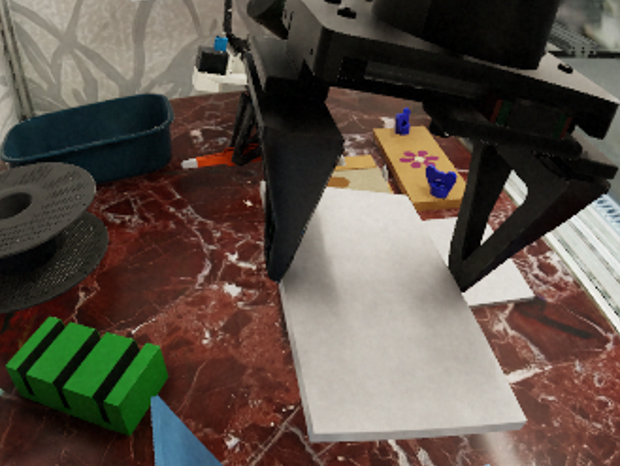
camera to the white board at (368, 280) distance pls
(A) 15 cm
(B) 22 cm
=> B
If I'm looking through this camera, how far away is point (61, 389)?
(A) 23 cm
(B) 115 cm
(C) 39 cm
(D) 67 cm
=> C
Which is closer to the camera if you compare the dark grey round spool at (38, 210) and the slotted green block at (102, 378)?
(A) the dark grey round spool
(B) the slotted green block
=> B
